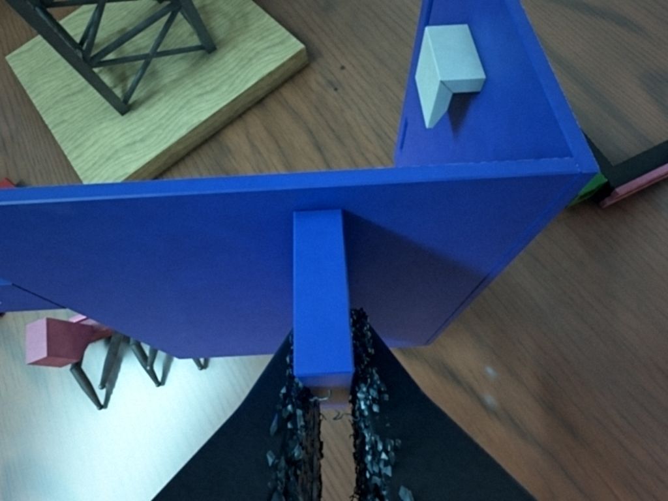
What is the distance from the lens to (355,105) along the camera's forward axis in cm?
27.4

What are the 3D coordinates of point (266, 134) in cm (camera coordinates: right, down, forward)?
(-5.1, -8.8, 27.6)

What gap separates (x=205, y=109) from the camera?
270 millimetres

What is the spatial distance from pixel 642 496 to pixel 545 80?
0.713ft

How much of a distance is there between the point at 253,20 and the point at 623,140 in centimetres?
28.2

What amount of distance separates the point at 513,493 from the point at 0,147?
0.418 m

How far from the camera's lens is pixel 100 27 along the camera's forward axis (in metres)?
0.316

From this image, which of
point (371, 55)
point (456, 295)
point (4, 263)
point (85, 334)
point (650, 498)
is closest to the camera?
point (4, 263)

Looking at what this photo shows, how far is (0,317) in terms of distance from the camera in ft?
0.838

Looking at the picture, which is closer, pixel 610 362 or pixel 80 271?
pixel 80 271

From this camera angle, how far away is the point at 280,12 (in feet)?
1.038

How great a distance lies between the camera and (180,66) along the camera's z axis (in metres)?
0.288

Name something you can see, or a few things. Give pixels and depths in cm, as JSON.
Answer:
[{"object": "pink spiked bar", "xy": [72, 336], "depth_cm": 21.0}]

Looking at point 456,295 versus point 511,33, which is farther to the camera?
point 456,295

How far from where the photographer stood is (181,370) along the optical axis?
22.6cm

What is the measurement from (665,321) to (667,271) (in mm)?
29

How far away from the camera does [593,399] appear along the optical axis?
19.2 cm

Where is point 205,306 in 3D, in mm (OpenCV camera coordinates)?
(-35, 15, 100)
